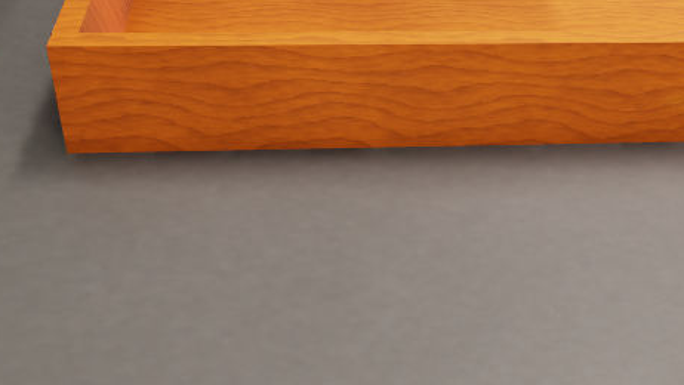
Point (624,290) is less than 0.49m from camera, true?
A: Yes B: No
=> A
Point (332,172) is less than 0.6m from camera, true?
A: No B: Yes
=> B
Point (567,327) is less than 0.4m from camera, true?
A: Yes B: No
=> A
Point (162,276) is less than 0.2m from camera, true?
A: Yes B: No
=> B
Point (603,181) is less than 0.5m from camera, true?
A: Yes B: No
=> A
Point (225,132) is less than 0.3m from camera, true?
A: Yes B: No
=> B
